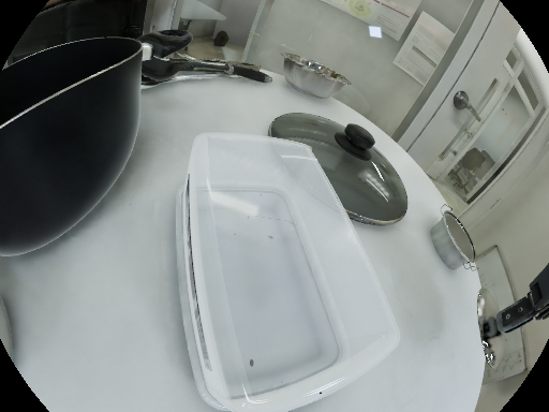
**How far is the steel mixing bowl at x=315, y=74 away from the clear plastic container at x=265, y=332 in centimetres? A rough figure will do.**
~48 cm

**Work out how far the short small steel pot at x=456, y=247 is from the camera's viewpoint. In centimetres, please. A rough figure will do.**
~22 cm

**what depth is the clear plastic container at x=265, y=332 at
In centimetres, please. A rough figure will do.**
~6 cm

